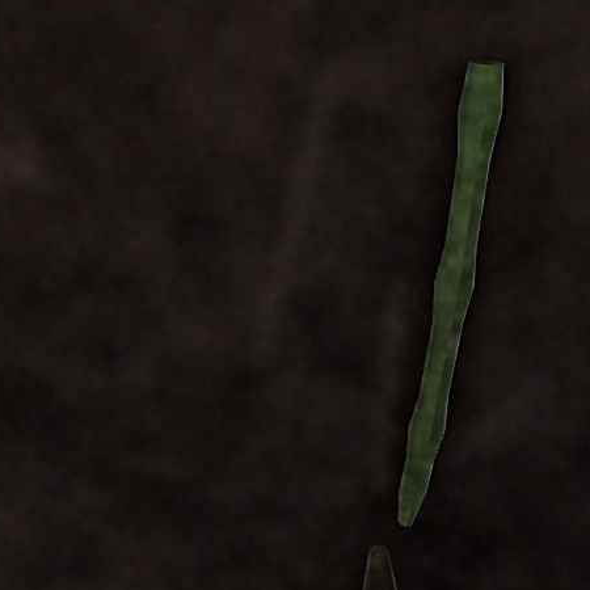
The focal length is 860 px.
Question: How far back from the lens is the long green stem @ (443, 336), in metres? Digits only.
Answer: 0.143

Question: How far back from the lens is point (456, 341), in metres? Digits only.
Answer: 0.144

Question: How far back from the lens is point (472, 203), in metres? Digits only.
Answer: 0.134

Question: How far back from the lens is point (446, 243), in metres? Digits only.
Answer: 0.139

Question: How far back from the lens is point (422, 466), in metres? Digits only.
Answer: 0.153

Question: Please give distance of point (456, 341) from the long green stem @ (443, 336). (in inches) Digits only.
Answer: 0.1

